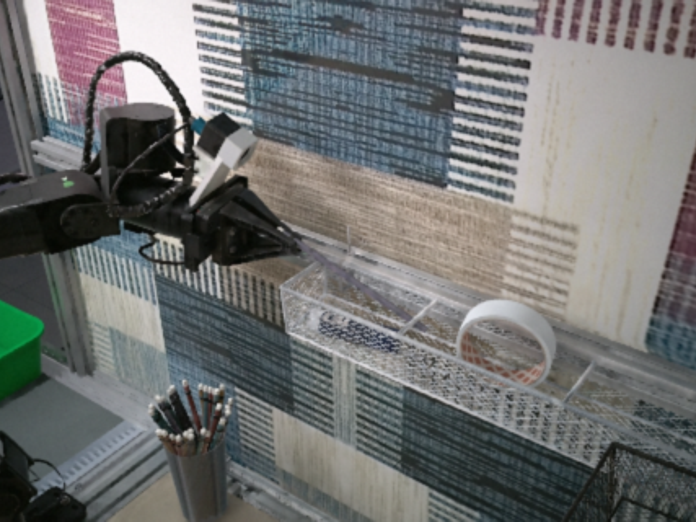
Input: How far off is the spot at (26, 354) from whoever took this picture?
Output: about 125.6 cm
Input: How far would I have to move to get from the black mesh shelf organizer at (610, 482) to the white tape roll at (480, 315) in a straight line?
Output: about 17.2 cm
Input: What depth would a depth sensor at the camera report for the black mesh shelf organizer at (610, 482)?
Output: about 62.5 cm
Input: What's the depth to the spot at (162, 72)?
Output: about 76.1 cm
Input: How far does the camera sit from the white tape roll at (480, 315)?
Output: about 68.4 cm
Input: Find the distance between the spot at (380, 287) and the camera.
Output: about 80.5 cm
